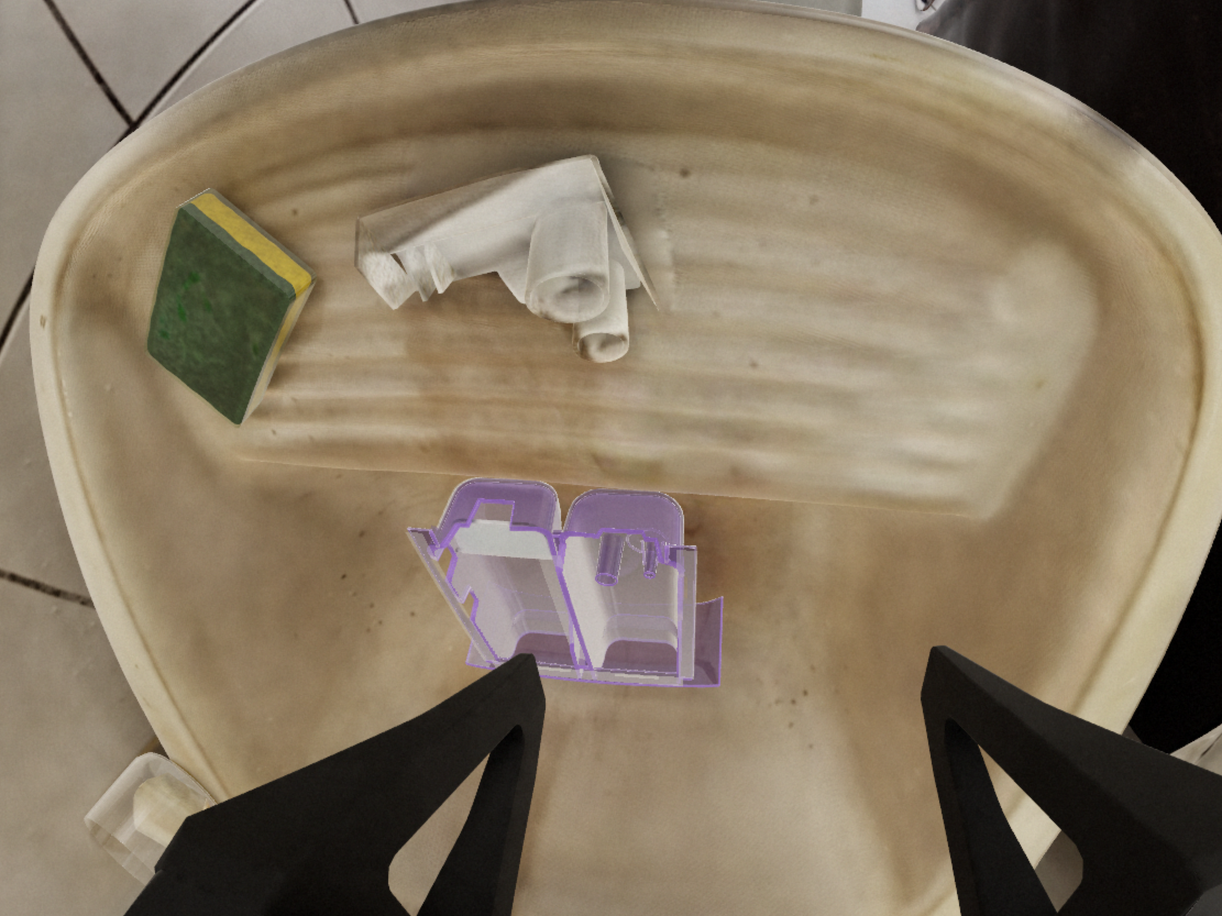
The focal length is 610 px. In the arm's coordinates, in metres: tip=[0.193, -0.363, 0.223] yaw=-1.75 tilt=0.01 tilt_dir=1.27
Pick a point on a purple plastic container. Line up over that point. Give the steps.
Purple plastic container: at (521, 577)
Where the gripper would land: (731, 414)
Offset right in the image ≈ -0.173 m
Offset up in the image ≈ -0.173 m
Image right, in the arm's axes = (cos(yaw), sin(yaw)) = (cos(-1.75), sin(-1.75)) = (-0.178, -0.984)
Image up, in the arm's axes = (-sin(yaw), cos(yaw)) = (0.984, -0.178)
Move = offset right * image right + offset up * image up = -0.173 * (-0.178, -0.984) + (-0.173) * (0.984, -0.178) = (-0.139, 0.201) m
Target = tip + move = (0.193, -0.363) + (-0.139, 0.201) = (0.054, -0.162) m
Length of the move = sqrt((-0.139)^2 + 0.201^2) = 0.244 m
Lined up to begin with (within 0.02 m)? 0.244 >= 0.02, so no
